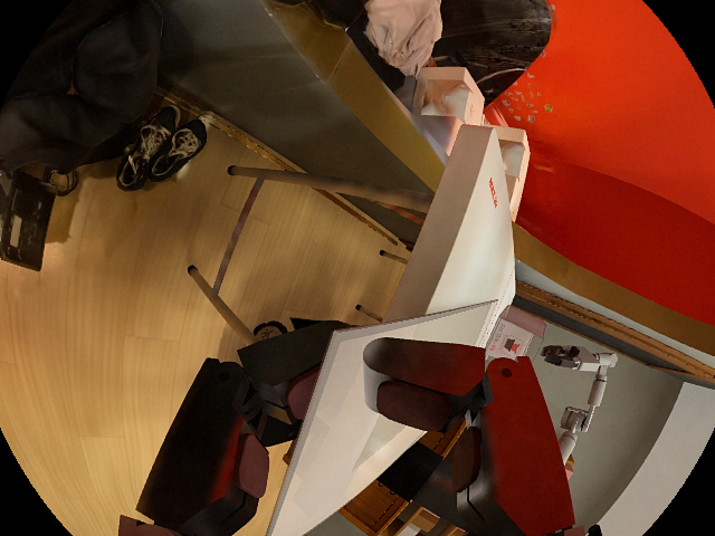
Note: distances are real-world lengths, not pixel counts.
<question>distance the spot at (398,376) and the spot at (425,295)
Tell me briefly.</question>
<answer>roughly 112 mm</answer>
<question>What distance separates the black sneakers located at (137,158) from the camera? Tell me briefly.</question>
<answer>Approximately 430 mm.</answer>
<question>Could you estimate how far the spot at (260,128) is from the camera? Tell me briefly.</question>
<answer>It's roughly 614 mm from the lens.</answer>
